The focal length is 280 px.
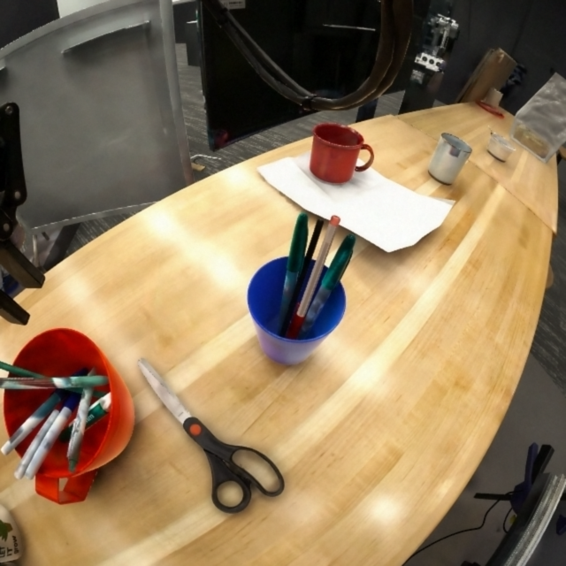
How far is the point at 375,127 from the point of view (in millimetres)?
629

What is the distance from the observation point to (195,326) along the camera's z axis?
1.002ft

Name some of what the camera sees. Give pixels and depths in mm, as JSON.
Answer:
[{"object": "whitish container", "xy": [495, 147], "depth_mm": 638}, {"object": "dark red mug", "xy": [329, 149], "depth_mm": 405}]

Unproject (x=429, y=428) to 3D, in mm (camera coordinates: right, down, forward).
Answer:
(163, 162, 254)

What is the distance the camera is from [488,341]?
316 mm

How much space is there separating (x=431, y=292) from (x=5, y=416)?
1.714ft

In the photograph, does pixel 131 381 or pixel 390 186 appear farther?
pixel 390 186

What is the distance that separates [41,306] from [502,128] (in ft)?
5.709

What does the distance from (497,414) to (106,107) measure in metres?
1.540

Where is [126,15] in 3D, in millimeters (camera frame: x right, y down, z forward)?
(-581, -996, 579)

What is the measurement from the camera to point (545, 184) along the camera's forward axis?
25.87 inches

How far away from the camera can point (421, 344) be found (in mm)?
311

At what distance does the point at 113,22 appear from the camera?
582mm

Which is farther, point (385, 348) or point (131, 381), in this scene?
point (385, 348)

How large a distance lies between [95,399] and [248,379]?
0.579ft

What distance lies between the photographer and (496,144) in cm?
63.0

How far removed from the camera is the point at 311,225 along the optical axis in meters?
0.403

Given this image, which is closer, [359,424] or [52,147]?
[359,424]
